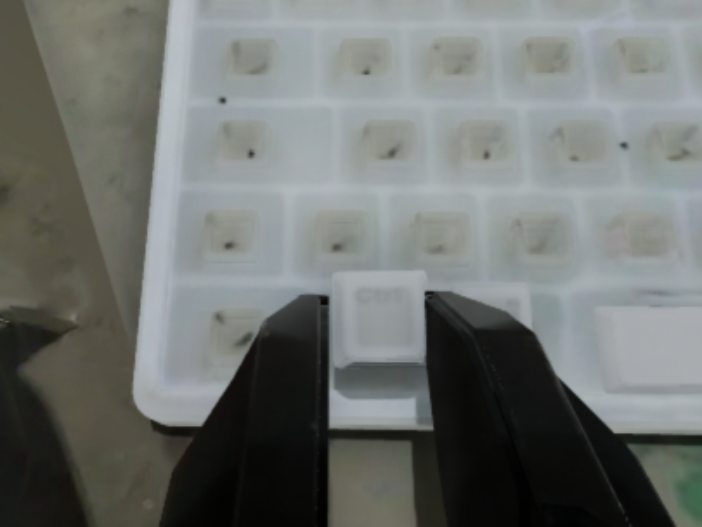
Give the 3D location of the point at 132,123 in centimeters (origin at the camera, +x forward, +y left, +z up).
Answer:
(14.7, 5.2, 3.3)

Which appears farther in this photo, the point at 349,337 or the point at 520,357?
the point at 349,337

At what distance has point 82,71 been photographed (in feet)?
0.495

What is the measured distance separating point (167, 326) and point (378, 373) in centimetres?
4.1

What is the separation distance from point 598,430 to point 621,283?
0.203 feet

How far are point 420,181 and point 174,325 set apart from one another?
5.7 centimetres

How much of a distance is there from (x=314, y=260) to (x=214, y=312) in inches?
0.86

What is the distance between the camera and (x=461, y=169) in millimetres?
131

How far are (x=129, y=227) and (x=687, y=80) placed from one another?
124 mm

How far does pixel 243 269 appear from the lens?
0.414 feet

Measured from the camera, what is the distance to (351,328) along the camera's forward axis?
0.337 ft

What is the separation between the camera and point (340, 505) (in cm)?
12.2

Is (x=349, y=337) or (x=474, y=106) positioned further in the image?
(x=474, y=106)

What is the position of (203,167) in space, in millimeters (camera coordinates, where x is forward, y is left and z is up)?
(131, 31, 20)

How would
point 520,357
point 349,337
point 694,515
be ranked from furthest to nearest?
point 694,515
point 349,337
point 520,357

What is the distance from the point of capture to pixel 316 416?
6.6 centimetres

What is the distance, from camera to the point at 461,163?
13.0 cm

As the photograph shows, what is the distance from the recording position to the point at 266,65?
0.137m

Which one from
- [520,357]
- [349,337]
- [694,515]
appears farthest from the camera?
[694,515]

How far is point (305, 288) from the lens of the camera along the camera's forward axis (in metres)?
0.126

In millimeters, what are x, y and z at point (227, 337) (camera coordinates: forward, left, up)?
(123, 24, -14)

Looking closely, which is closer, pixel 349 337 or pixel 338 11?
pixel 349 337
